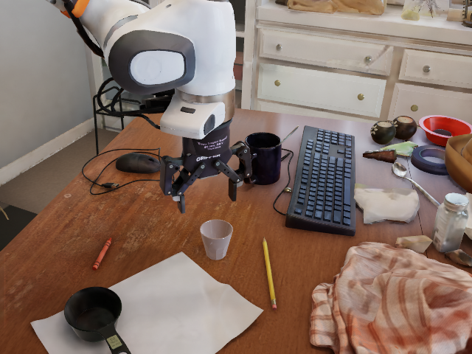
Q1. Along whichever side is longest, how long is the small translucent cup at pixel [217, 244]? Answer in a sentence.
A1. From one end to the other, the small translucent cup at pixel [217, 244] is roughly 73 mm.

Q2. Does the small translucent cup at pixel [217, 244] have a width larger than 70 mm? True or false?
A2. False

